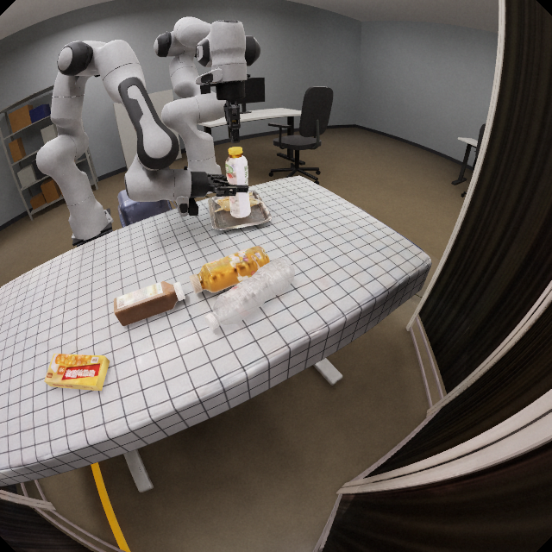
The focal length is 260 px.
(1) Between the point at 77,286 and the clear water bottle located at 248,302, what's closest to the camera?
Solution: clear water bottle located at 248,302
(2) For this image, is the camera closer to the point at 124,47 or not, when compared with the point at 124,242? Yes or no?
Solution: yes
(3) what depth is the yellow food box located at 58,374 at
Give it in centimetres. No need to be exact.
Solution: 38
(4) how far is it the yellow food box located at 58,374 to the brown drink bottle located at 140,306
Give it in centimetres. No need to be exact.
Solution: 24
(5) Which has the larger depth value, the brown drink bottle located at 140,306 or the point at 268,194?
Solution: point at 268,194
